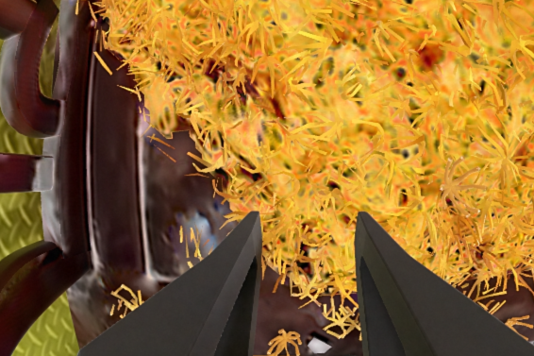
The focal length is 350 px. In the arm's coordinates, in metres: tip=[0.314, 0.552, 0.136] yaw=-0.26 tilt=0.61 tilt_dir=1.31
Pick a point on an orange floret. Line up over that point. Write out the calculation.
Orange floret: pixel (282, 341)
Where the gripper would land: (306, 206)
Error right in the image ≈ -0.016 m
Error up in the image ≈ -0.090 m
Image right, in the arm's axes = (cos(yaw), sin(yaw)) = (cos(-0.26), sin(-0.26)) = (0.966, -0.257)
Image up, in the arm's axes = (-sin(yaw), cos(yaw)) = (0.257, 0.966)
Move = error right × image right + error up × image up = -0.016 × (0.966, -0.257) + (-0.090) × (0.257, 0.966) = (-0.039, -0.083) m
Target = tip + move = (0.314, 0.552) + (-0.039, -0.083) = (0.275, 0.469) m
Distance to move = √((-0.039)² + (-0.083)²) = 0.092 m
Lined up before moving (within 0.02 m)? 0.092 ≥ 0.02, so no
